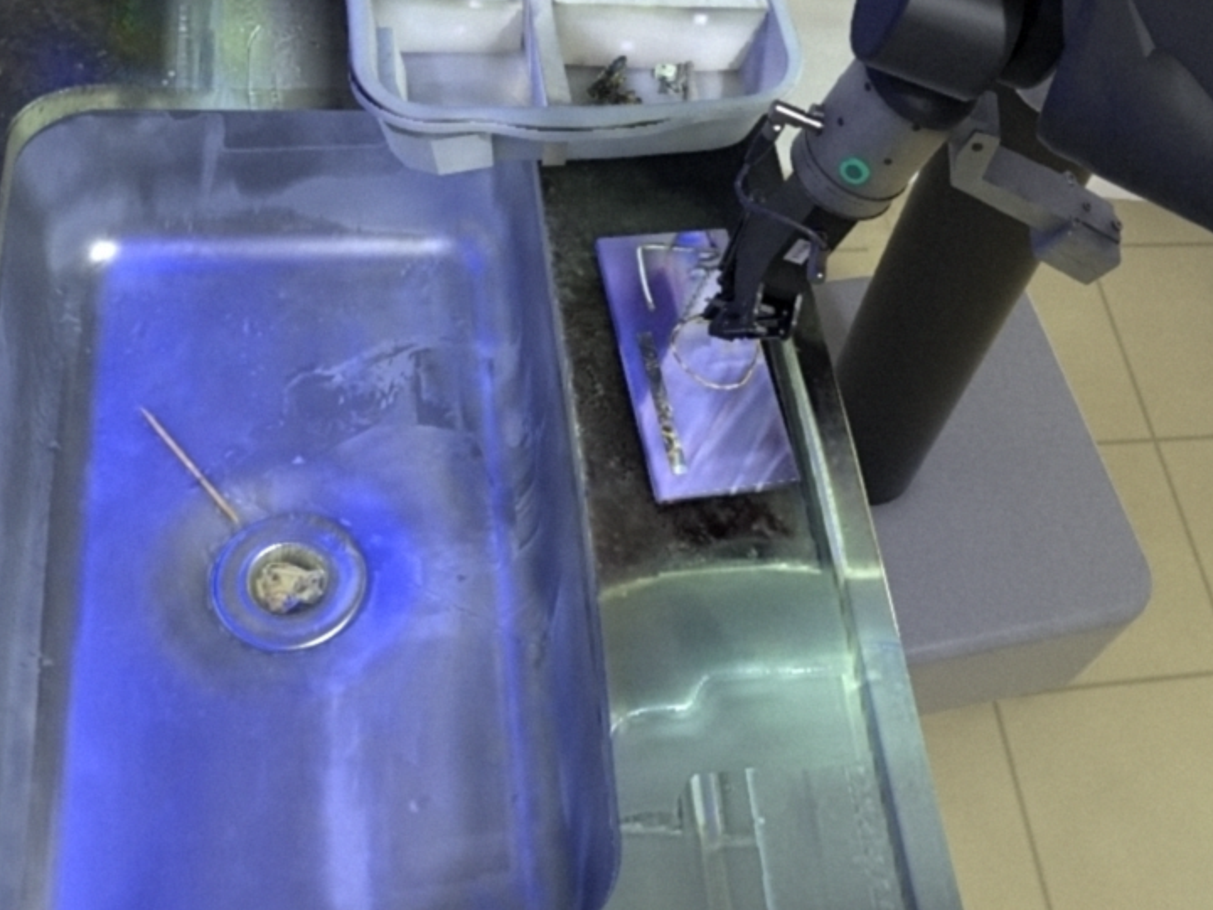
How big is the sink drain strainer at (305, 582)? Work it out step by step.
Physical size ≈ 8.9 cm
Edges: (209, 582), (365, 582)
Size in pixels = 365 - 209 = 156 px
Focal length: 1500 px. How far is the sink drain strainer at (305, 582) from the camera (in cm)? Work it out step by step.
Depth = focal length · physical size / size in pixels = 1500 · 8.9 / 156 = 85.6 cm
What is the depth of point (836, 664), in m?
0.780
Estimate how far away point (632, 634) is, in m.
0.765
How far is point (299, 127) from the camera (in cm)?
95.2
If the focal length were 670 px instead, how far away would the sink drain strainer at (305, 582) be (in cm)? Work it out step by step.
Depth = focal length · physical size / size in pixels = 670 · 8.9 / 156 = 38.2 cm
